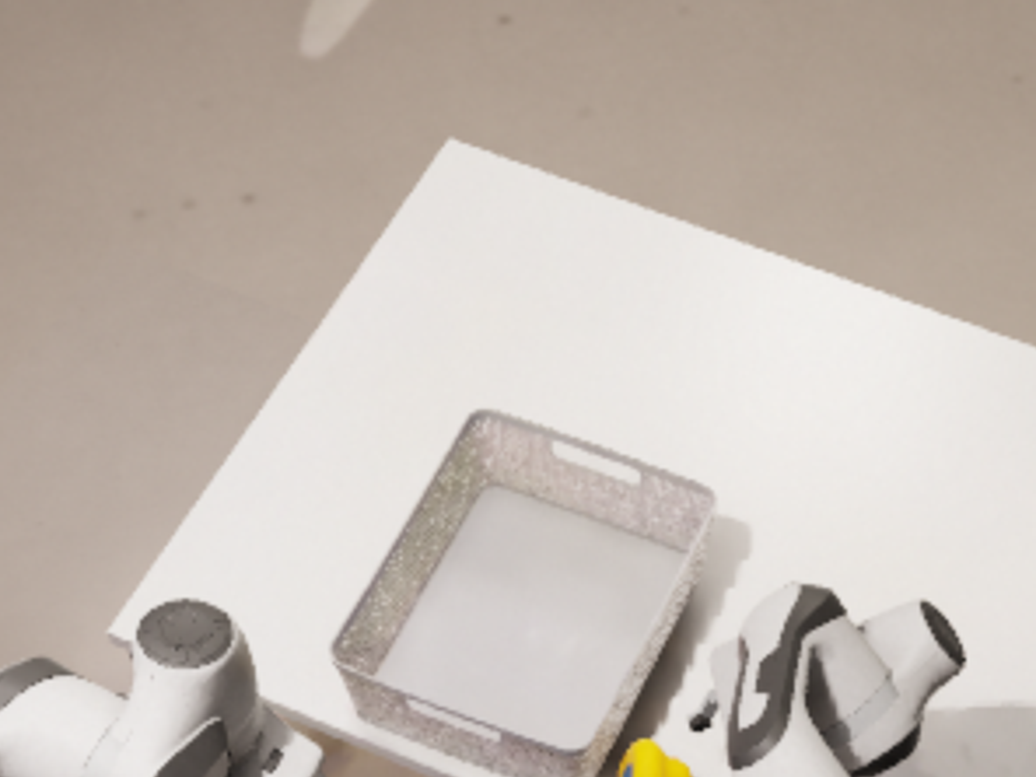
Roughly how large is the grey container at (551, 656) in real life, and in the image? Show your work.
Actual size ≈ 35.8 cm
Edges: (442, 752), (596, 444)
Apparent size = √((596 - 442)² + (752 - 444)²) = 344 px
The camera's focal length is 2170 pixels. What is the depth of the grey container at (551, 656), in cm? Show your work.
Distance = focal length · actual size / apparent size = 2170 · 35.8 / 344 = 225.8 cm
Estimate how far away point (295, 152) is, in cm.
361.4
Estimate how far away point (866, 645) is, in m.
1.86
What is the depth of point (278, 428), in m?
2.38
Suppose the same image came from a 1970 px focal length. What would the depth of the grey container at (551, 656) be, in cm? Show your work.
Distance = focal length · actual size / apparent size = 1970 · 35.8 / 344 = 205.0 cm
